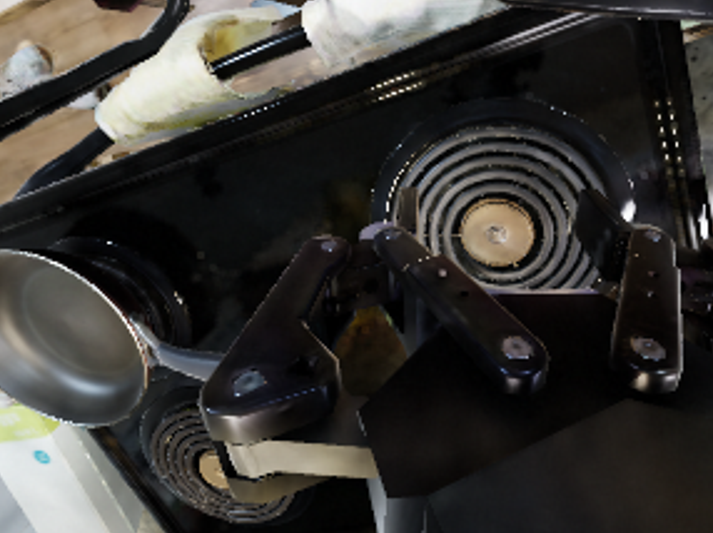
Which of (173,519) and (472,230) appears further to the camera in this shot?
(173,519)

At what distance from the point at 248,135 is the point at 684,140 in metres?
0.365

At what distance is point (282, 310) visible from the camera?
98mm

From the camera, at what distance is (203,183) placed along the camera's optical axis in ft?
1.336

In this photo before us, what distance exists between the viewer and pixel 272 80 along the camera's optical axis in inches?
49.16

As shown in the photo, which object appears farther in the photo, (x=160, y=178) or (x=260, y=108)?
(x=160, y=178)

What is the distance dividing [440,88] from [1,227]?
1.621 feet

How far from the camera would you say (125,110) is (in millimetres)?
462

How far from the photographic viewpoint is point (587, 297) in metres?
0.092

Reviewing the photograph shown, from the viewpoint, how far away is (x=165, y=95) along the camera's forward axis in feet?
1.445

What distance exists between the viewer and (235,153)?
379 mm

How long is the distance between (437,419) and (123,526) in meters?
0.843

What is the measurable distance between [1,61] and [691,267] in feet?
6.807

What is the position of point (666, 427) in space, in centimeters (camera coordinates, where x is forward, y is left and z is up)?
(3.9, -3.3, -1.6)

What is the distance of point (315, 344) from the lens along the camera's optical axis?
8.7cm

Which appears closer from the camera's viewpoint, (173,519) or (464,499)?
(464,499)

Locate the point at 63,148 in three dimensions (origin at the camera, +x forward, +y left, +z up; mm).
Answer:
(1640, 1037, 478)

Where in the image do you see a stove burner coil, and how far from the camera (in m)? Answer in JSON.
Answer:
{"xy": [504, 242], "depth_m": 0.326}

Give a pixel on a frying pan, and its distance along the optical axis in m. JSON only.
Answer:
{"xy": [46, 327], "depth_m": 0.543}
